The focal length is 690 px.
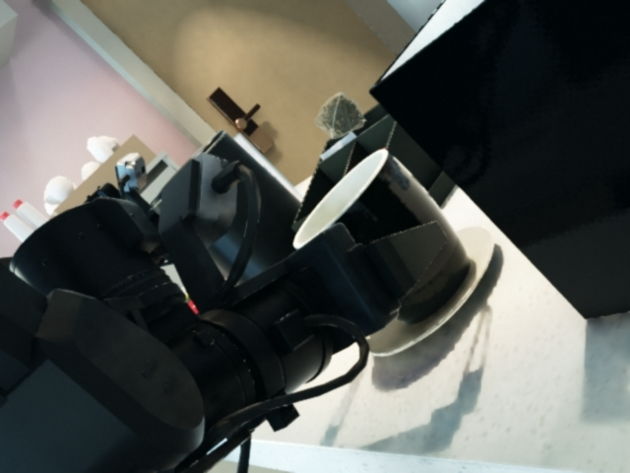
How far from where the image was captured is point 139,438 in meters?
0.21

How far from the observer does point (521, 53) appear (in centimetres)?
24.4

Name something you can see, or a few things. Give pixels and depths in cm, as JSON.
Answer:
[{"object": "tea bag", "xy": [343, 117], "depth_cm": 68.4}]

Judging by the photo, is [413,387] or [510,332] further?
[413,387]

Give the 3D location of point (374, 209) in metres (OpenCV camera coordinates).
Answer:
(0.036, -0.016, 0.415)

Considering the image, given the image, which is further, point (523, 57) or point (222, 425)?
point (222, 425)

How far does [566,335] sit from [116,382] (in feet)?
0.72

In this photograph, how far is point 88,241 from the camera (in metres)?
0.31

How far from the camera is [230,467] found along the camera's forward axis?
1504 mm

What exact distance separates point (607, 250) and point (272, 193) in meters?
0.51

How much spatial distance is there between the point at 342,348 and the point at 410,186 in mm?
123

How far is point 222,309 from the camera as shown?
1.146ft

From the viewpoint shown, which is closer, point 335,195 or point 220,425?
point 220,425

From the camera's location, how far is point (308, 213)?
741mm

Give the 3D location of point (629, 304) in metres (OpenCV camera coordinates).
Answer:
(0.140, 0.030, 0.306)

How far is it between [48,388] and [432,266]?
0.891ft

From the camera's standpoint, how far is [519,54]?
24.5 cm

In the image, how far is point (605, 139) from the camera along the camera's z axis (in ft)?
0.82
